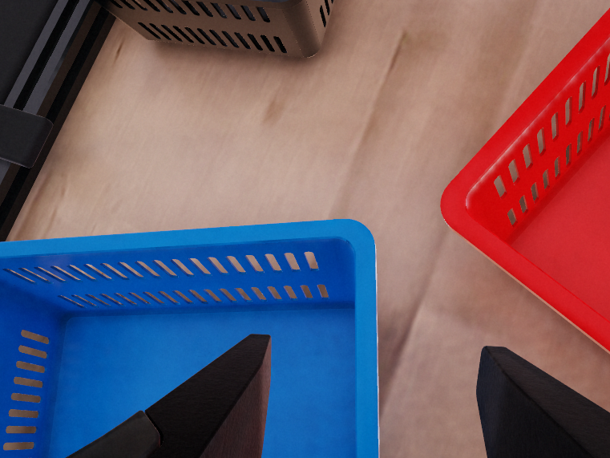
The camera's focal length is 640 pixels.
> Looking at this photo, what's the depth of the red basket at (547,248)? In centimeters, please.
22.9cm
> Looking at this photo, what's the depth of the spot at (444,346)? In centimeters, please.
23.1cm
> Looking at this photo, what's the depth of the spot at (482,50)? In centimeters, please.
26.3cm
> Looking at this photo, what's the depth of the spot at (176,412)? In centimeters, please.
7.8cm
